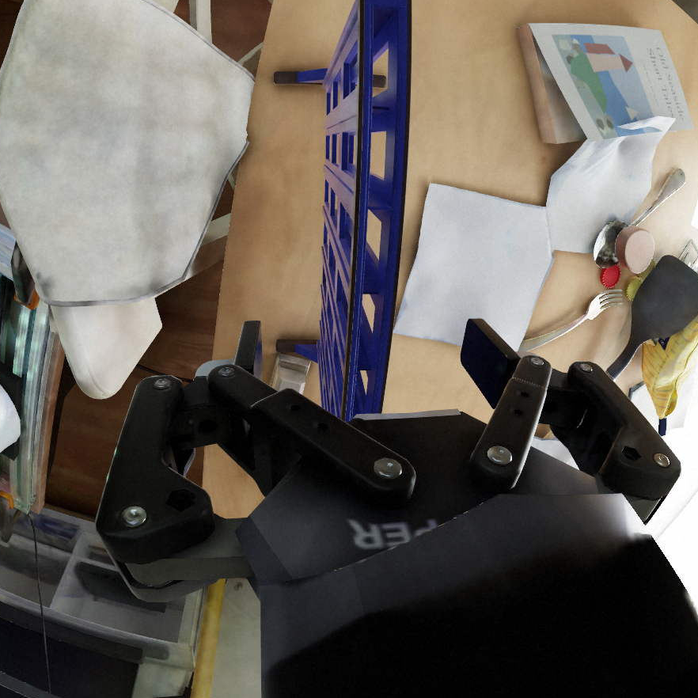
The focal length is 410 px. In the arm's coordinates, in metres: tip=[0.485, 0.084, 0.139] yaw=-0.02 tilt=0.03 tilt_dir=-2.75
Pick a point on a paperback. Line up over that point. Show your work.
Paperback: pixel (611, 93)
Where the gripper would land: (331, 234)
Error right in the image ≈ 0.270 m
Error up in the image ≈ 0.162 m
Image right, in the arm's axes = (cos(yaw), sin(yaw)) = (cos(-0.02), sin(-0.02)) = (1.000, -0.020)
Image up, in the arm's axes = (-sin(yaw), cos(yaw)) = (0.020, 1.000)
Move = error right * image right + error up * image up = 0.270 * (1.000, -0.020) + 0.162 * (0.020, 1.000) = (0.273, 0.157) m
New position = tip + move = (0.485, 0.084) + (0.273, 0.157) = (0.758, 0.241) m
Distance to move = sqrt(0.273^2 + 0.157^2) = 0.315 m
Lined up to begin with (within 0.02 m)? 0.315 >= 0.02, so no
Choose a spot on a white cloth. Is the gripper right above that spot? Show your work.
White cloth: pixel (127, 209)
Where the gripper would land: (331, 234)
Error right in the image ≈ -0.135 m
Error up in the image ≈ 0.039 m
Image right, in the arm's axes = (cos(yaw), sin(yaw)) = (cos(-0.02), sin(-0.02)) = (1.000, -0.020)
Image up, in the arm's axes = (-sin(yaw), cos(yaw)) = (0.020, 1.000)
Move = error right * image right + error up * image up = -0.135 * (1.000, -0.020) + 0.039 * (0.020, 1.000) = (-0.134, 0.042) m
New position = tip + move = (0.485, 0.084) + (-0.134, 0.042) = (0.351, 0.126) m
Distance to move = sqrt((-0.134)^2 + 0.042^2) = 0.140 m
Lined up (within 0.02 m)? 0.140 >= 0.02, so no
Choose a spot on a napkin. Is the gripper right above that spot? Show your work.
Napkin: pixel (462, 270)
Where the gripper would land: (331, 234)
Error right in the image ≈ 0.140 m
Error up in the image ≈ -0.042 m
Image right, in the arm's axes = (cos(yaw), sin(yaw)) = (cos(-0.02), sin(-0.02)) = (1.000, -0.020)
Image up, in the arm's axes = (-sin(yaw), cos(yaw)) = (0.020, 1.000)
Move = error right * image right + error up * image up = 0.140 * (1.000, -0.020) + (-0.042) * (0.020, 1.000) = (0.139, -0.045) m
New position = tip + move = (0.485, 0.084) + (0.139, -0.045) = (0.624, 0.039) m
Distance to move = sqrt(0.139^2 + (-0.045)^2) = 0.146 m
Lined up (within 0.02 m)? 0.146 >= 0.02, so no
